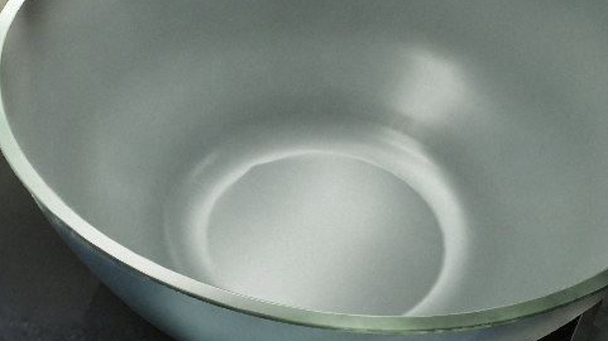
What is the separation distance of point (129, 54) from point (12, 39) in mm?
94

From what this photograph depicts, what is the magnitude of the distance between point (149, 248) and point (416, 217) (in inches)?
5.69

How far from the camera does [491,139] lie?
43.8cm

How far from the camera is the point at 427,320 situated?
0.233 m

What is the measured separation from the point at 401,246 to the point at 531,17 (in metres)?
0.143

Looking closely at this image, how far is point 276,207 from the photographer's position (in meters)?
0.430

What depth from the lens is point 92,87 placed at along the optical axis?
15.49 inches

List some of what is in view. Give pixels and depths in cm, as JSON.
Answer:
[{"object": "large bowl", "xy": [158, 72], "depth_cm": 43.2}]

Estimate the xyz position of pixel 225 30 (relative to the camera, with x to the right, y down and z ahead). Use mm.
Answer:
(-45, -81, 455)

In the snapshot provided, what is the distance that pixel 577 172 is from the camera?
0.391m

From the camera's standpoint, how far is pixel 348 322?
23.0 cm

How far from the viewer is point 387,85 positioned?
469 millimetres

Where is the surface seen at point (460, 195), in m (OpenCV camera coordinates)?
(0.086, 0.013, 0.439)

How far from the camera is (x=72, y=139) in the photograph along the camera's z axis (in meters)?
0.370
